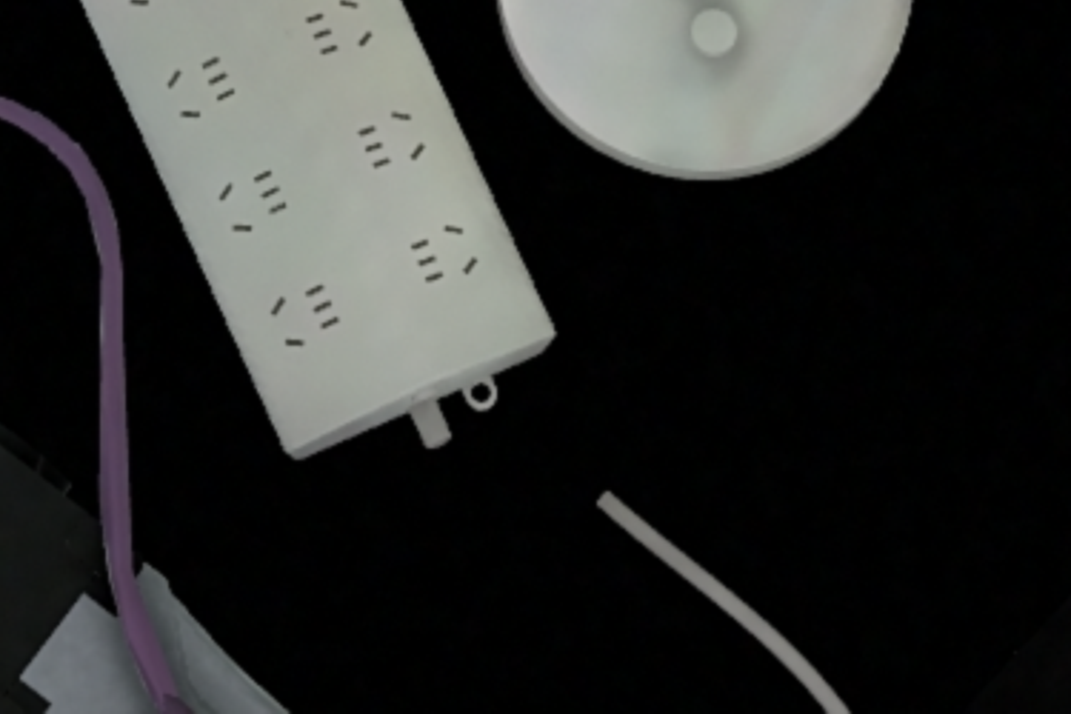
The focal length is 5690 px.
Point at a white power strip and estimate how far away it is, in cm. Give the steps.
Position in the image: (375, 187)
Endpoints: (183, 223), (447, 100)
Apparent size = √((447 - 183)² + (223 - 100)²) = 291 px
Real size ≈ 10.4 cm
Distance from the camera = focal length · real size / apparent size = 5690 · 10.4 / 291 = 203.4 cm
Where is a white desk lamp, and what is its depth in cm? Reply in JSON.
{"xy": [772, 24], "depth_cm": 205.9}
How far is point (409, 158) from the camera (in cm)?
202.1
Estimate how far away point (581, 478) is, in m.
2.029
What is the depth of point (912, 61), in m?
2.075
